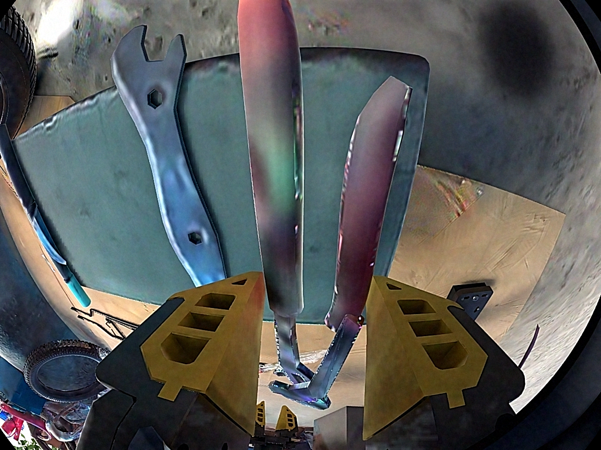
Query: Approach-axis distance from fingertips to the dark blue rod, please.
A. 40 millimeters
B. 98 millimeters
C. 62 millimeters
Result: A
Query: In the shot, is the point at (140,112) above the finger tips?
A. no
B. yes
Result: B
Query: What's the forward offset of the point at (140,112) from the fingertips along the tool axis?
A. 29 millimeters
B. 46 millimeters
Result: B
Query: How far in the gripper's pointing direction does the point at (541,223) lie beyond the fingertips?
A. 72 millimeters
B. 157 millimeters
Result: B
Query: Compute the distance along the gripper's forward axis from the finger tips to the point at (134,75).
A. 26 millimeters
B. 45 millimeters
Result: B
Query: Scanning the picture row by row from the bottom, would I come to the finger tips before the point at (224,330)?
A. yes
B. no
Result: B
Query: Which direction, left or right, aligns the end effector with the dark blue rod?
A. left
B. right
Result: A
